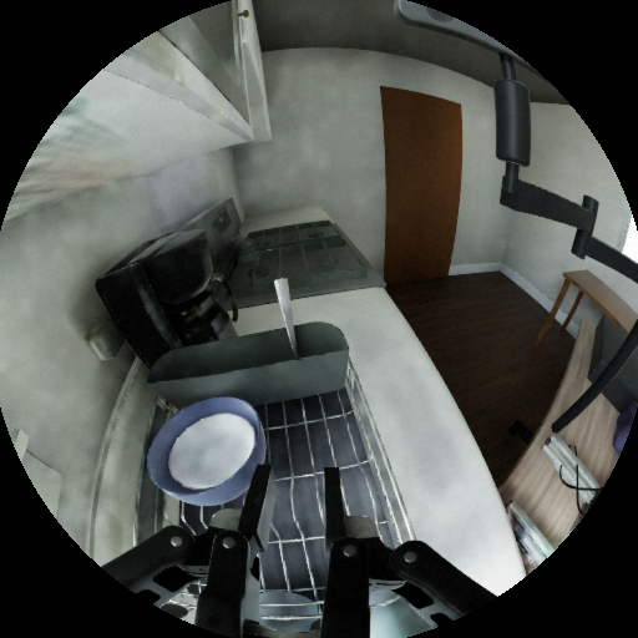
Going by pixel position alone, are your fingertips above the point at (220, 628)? yes
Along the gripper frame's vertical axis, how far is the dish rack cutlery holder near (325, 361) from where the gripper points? 0.021 m down
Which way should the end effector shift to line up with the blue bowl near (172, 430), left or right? left
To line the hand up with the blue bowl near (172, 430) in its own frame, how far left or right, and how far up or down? 0.209 m left, 0.122 m down
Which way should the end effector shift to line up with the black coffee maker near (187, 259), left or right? left
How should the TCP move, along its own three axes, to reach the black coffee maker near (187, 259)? 0.186 m left, 0.123 m up, 0.230 m forward
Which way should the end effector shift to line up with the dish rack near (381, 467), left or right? right
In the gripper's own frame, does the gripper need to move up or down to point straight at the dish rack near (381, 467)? down
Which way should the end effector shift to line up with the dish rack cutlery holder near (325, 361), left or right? right
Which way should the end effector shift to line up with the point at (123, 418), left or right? left
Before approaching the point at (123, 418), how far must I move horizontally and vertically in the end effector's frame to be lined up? 0.354 m left, 0.144 m down
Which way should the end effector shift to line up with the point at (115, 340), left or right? left
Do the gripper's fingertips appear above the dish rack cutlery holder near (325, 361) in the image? no
